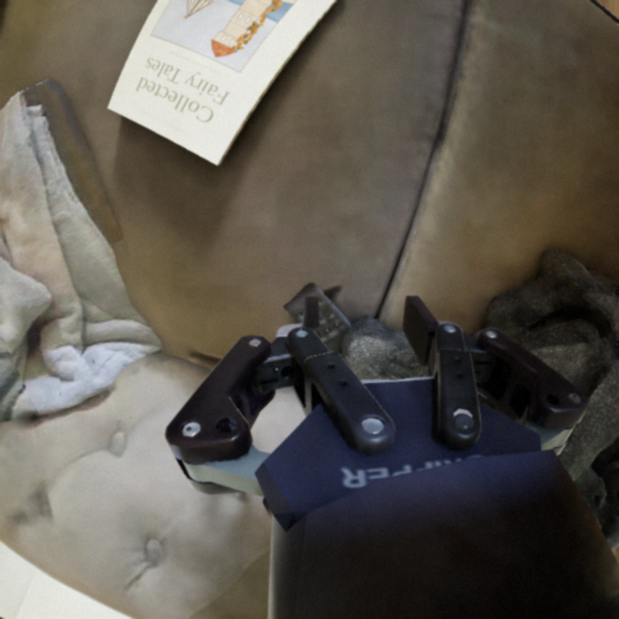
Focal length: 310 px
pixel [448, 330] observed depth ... 124 millimetres
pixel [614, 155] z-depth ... 182 millimetres
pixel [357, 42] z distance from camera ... 187 millimetres
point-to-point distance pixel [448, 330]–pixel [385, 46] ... 233 millimetres
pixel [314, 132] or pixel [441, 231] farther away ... pixel [441, 231]
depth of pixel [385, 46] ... 189 millimetres
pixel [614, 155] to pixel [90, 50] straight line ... 534 millimetres
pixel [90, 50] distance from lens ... 181 millimetres
